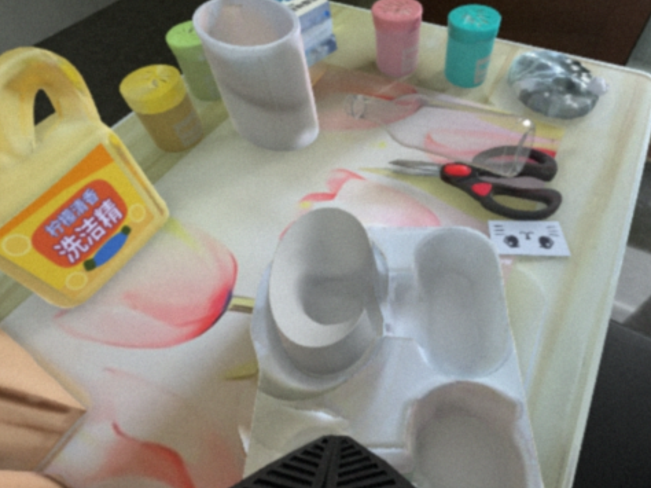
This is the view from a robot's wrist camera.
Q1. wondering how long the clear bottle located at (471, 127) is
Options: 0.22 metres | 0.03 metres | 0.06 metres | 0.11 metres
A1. 0.22 metres

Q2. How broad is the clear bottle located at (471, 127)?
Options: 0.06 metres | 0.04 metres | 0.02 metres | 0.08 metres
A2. 0.06 metres

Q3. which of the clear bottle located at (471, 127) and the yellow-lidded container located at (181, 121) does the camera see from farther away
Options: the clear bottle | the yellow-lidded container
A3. the yellow-lidded container

